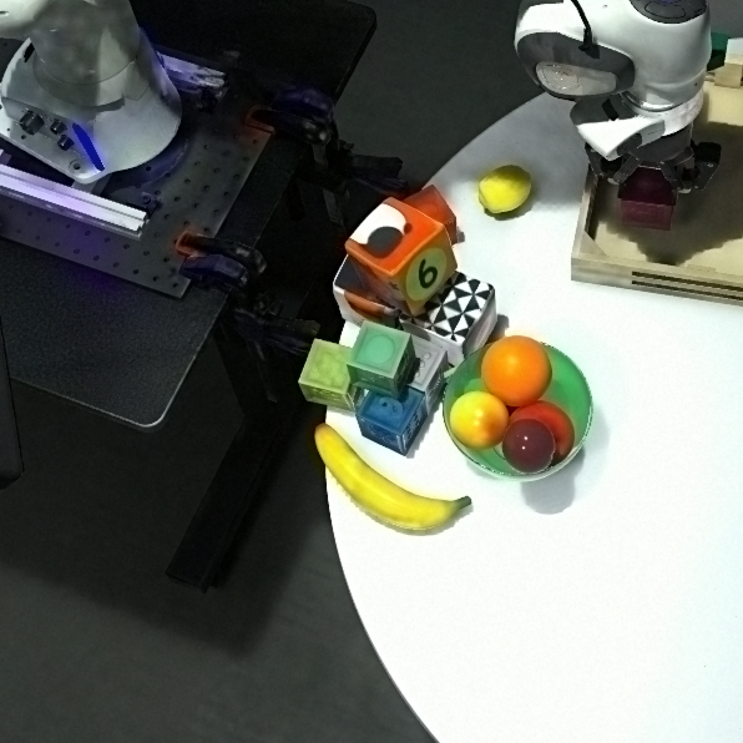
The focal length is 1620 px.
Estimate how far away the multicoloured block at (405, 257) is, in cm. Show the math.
Real span ≈ 10.6 cm
Opposite edges: (364, 219), (438, 288)
Apparent span = sqrt((438 - 364)^2 + (288 - 219)^2) = 101 px
Distance from the camera = focal length * real span / apparent span = 1620 * 10.6 / 101 = 170.0 cm
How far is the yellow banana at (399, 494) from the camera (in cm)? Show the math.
Real span ≈ 15.3 cm
Opposite edges: (319, 453), (448, 519)
Apparent span = sqrt((448 - 319)^2 + (519 - 453)^2) = 145 px
Distance from the camera = focal length * real span / apparent span = 1620 * 15.3 / 145 = 170.9 cm
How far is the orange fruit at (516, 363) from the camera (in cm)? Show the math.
Real span ≈ 7.1 cm
Opposite edges: (516, 335), (516, 406)
Apparent span = 406 - 335 = 71 px
Distance from the camera = focal length * real span / apparent span = 1620 * 7.1 / 71 = 162.0 cm
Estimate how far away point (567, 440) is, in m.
1.644
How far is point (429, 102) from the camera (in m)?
2.835
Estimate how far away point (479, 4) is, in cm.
293.4
